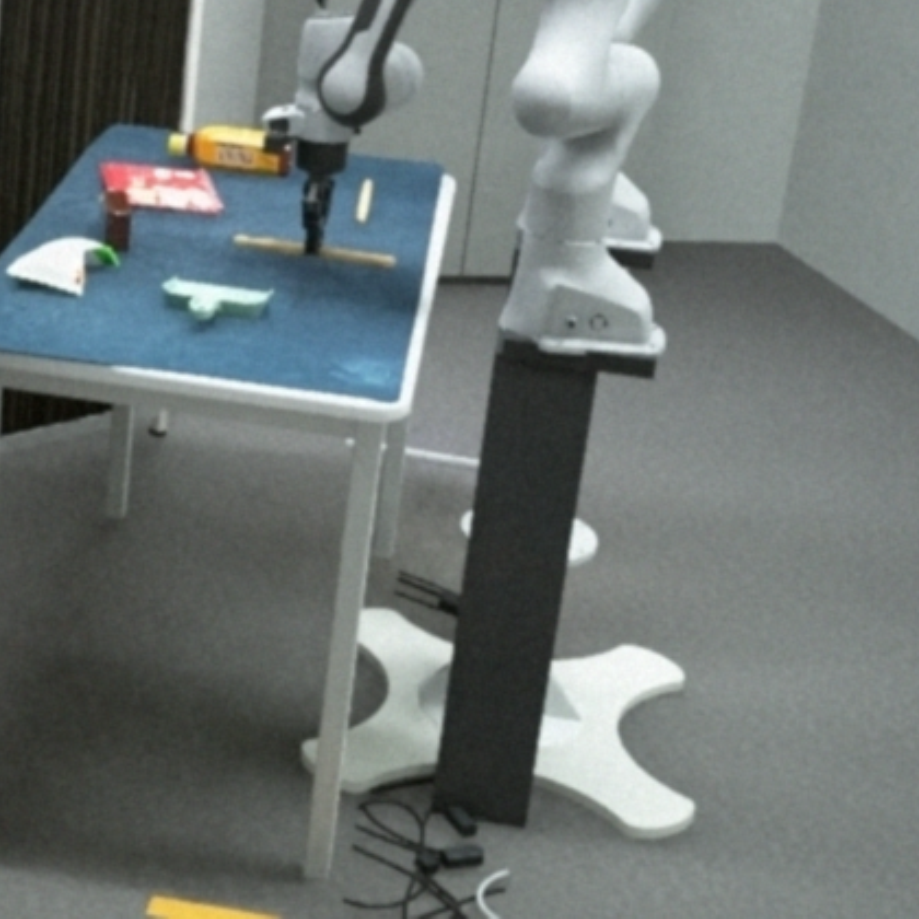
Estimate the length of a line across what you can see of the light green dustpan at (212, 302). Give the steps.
True size ≈ 13.2 cm
Edge pixels: (166, 296), (262, 309)
Apparent size = sqrt((262 - 166)^2 + (309 - 296)^2) = 97 px
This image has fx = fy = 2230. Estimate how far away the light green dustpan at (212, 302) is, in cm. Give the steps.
Distance from the camera = focal length * true size / apparent size = 2230 * 13.2 / 97 = 303.5 cm
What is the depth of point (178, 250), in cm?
329.1
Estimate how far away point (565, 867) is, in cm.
315.5
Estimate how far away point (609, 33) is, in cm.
284.9
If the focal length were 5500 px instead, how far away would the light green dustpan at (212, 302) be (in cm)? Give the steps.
Distance from the camera = focal length * true size / apparent size = 5500 * 13.2 / 97 = 748.5 cm
